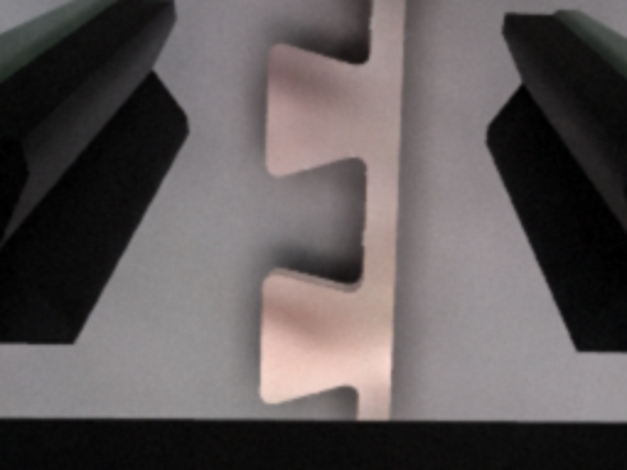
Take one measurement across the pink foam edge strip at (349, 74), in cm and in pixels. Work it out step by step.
Actual size: about 2.7 cm
Opposite edges: (268, 71), (402, 76)
Size in pixels = sqrt((402 - 268)^2 + (76 - 71)^2) = 134 px
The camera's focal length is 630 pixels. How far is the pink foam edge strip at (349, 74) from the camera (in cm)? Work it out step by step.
Distance from the camera = focal length * actual size / size in pixels = 630 * 2.7 / 134 = 12.7 cm
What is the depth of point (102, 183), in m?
0.07
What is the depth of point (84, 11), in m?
0.08
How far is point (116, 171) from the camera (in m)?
0.08
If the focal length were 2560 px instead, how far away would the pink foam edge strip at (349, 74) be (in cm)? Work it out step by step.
Distance from the camera = focal length * actual size / size in pixels = 2560 * 2.7 / 134 = 51.6 cm
